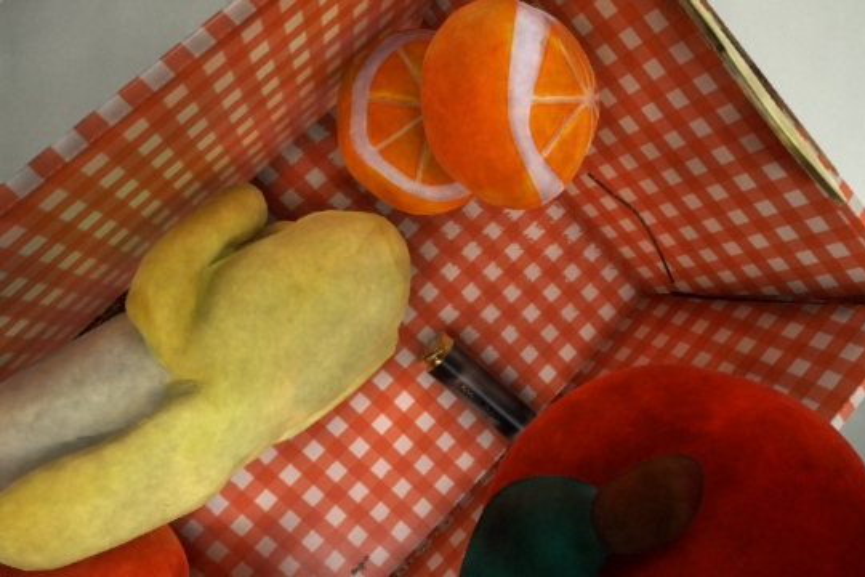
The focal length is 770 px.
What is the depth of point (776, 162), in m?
0.212
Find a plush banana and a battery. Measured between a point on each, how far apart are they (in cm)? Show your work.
Plush banana: pixel (277, 306), depth ≈ 20.2 cm
Battery: pixel (479, 393), depth ≈ 26.1 cm
Gap in the image plane ≈ 5.9 cm
Depth gap = 26.1 − 20.2 = 5.9 cm
Total distance = √(gap in the image plane² + depth gap²) = √(5.9² + 5.9²) = 8.3 cm
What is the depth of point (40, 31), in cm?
23.2
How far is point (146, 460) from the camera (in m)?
0.187
